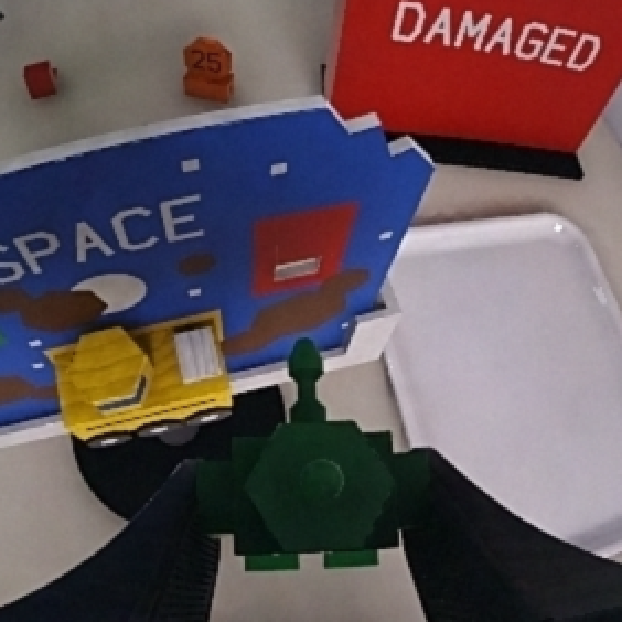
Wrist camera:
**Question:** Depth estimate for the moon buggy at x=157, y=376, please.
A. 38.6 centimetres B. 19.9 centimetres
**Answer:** B. 19.9 centimetres

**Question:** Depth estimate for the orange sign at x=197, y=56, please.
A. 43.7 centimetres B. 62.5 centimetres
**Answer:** A. 43.7 centimetres

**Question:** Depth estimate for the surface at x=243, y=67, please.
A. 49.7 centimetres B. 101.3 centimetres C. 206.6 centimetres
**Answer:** A. 49.7 centimetres

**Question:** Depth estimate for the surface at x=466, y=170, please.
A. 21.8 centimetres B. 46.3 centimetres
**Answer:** B. 46.3 centimetres

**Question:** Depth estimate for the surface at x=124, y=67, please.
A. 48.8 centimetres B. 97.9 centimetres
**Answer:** A. 48.8 centimetres

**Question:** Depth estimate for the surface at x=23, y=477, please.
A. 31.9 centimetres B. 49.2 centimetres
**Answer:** A. 31.9 centimetres

